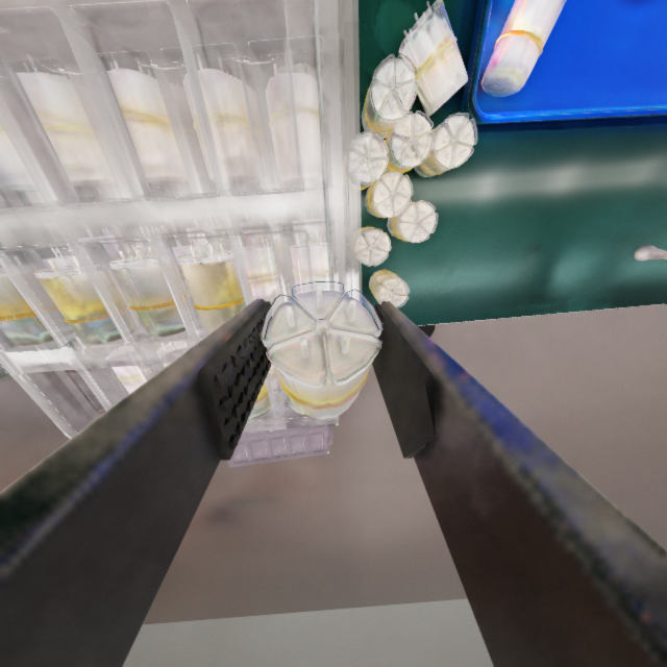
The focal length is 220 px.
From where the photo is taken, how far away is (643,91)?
231 mm

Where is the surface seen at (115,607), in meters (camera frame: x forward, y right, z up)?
(0.026, -0.025, -0.032)

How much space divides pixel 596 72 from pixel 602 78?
1.0 cm

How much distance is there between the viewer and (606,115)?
8.60 inches

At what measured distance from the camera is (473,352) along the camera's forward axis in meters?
1.26

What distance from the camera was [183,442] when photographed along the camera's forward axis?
0.04m

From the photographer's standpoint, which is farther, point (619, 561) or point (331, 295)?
point (331, 295)

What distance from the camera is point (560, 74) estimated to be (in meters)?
0.22

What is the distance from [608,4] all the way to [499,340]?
127.6 cm

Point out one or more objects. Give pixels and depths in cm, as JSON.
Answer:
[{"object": "filled clear tray", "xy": [352, 163], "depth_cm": 19.2}]

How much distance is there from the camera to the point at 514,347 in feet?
4.12

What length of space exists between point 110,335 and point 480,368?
157.1 cm

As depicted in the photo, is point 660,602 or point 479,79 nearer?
point 660,602

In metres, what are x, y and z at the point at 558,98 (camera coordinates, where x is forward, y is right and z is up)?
(0.232, 0.236, 0.247)

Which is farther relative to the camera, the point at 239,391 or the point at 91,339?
the point at 91,339

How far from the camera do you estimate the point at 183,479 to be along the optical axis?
0.04 meters

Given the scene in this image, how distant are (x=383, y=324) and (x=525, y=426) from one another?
0.05m

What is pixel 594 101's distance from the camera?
0.23 m
